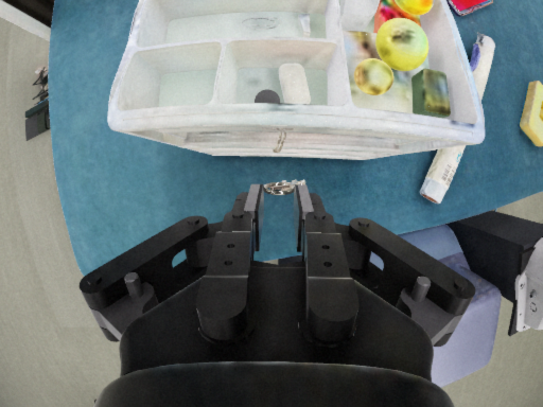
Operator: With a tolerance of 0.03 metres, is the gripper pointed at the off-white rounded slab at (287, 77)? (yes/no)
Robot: no
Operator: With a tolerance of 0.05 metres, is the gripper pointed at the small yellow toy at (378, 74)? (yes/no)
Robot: no
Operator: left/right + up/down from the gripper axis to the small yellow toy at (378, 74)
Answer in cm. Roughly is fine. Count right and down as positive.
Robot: [6, -7]
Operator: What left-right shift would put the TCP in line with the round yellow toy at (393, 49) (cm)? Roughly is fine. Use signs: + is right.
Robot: 7
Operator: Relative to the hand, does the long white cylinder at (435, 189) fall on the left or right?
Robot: right
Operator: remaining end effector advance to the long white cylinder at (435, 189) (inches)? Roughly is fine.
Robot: 7
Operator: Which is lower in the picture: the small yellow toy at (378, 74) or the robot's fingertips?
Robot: the robot's fingertips
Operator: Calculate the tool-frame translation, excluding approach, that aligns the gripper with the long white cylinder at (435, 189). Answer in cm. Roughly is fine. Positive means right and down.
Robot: [22, 6]
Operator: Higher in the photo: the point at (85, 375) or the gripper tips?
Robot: the gripper tips
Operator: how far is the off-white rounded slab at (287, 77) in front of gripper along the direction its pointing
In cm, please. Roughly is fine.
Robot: 3
